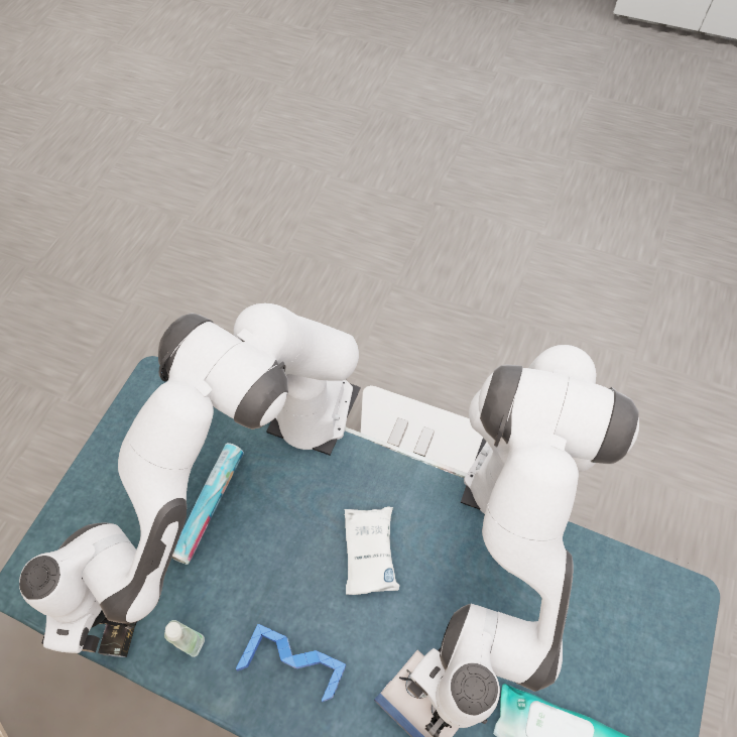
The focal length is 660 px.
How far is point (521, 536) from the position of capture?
88.5 centimetres

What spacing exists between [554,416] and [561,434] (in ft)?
0.085

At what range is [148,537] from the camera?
0.994 m

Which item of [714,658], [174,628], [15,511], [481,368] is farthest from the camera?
[481,368]

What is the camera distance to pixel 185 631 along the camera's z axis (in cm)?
125.0

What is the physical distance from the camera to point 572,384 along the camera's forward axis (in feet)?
3.009

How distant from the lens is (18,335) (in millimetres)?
2691

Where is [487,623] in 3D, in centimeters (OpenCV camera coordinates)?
(18.7, 40.1, 101.7)

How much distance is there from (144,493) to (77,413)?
1.705 m

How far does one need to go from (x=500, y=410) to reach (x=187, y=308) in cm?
210.0

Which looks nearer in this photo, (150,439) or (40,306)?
(150,439)

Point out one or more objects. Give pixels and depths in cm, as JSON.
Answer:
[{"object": "wet wipes pack", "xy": [537, 728], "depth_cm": 124.6}, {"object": "white soft pack", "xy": [370, 564], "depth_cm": 142.5}, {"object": "blue snake puzzle", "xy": [296, 659], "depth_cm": 128.4}, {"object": "blue plastic wrap roll", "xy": [227, 470], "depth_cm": 153.5}]

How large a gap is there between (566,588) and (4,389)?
7.758 ft

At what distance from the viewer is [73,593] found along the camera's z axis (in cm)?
103.8

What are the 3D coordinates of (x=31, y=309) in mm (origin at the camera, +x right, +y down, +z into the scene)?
(-1411, -246, 2763)

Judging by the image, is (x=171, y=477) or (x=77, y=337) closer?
(x=171, y=477)

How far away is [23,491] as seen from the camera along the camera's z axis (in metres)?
2.324

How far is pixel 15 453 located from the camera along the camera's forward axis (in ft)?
7.892
